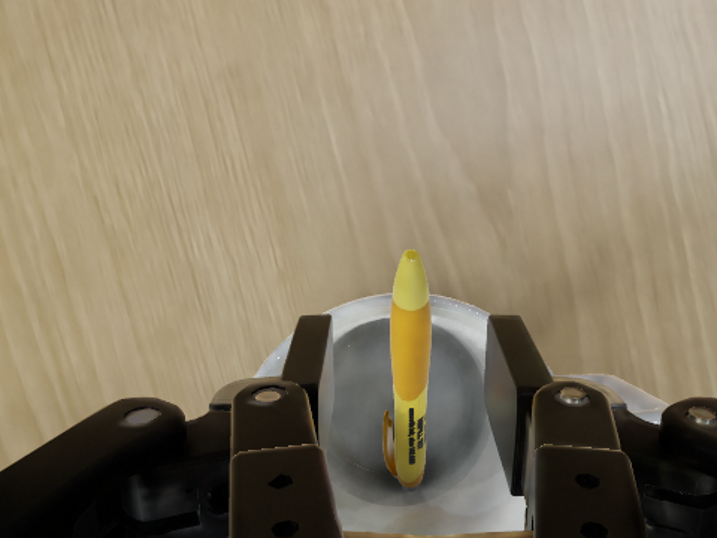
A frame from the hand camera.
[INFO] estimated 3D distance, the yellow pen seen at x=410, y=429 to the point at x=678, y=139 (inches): 6.0
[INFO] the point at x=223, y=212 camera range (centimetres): 27.6
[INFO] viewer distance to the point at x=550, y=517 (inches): 3.1
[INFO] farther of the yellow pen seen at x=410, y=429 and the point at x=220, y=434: yellow pen seen at x=410, y=429
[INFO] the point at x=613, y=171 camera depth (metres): 0.271
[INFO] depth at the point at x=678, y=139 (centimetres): 26.9
